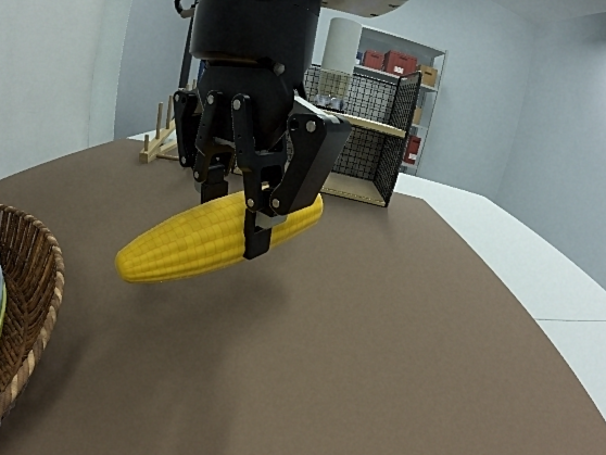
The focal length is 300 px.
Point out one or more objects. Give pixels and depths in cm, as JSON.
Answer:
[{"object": "white cylindrical container", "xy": [340, 76], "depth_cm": 52.2}, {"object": "yellow corn cob", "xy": [222, 245], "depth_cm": 18.0}, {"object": "wooden plate rack", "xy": [150, 151], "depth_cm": 51.6}]

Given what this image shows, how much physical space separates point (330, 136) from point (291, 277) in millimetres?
181

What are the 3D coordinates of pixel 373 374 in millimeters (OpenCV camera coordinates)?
(51, 106, 198)

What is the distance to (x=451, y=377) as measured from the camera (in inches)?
7.98

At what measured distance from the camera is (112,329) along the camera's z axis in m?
0.17

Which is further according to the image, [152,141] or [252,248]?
[152,141]

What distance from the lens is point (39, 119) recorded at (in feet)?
3.97

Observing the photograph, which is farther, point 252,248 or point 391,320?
point 391,320

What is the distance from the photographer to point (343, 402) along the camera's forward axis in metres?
0.17

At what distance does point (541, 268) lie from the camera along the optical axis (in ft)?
1.53

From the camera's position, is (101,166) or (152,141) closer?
(101,166)

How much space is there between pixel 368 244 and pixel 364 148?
358mm

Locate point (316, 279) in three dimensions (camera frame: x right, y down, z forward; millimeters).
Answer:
(14, 52, 299)

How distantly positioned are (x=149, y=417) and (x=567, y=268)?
2.572 ft

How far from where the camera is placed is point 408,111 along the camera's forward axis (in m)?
0.53

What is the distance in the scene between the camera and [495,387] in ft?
0.64

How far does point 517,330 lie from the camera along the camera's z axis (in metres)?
0.27

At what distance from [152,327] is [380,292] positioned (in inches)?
8.52
